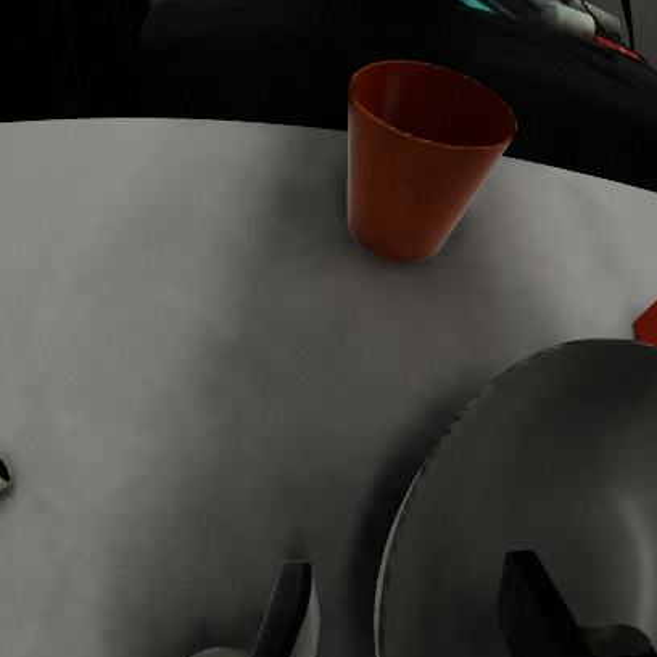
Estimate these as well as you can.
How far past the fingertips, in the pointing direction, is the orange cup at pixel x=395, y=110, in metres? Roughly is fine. 0.14 metres
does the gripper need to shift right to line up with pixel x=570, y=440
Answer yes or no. Yes
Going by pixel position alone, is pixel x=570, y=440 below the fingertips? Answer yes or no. No
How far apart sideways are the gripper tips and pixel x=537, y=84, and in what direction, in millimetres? Right: 130 millimetres
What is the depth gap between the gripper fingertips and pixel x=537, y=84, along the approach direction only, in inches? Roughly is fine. 10 inches
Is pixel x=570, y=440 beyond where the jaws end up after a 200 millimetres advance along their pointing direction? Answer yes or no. No
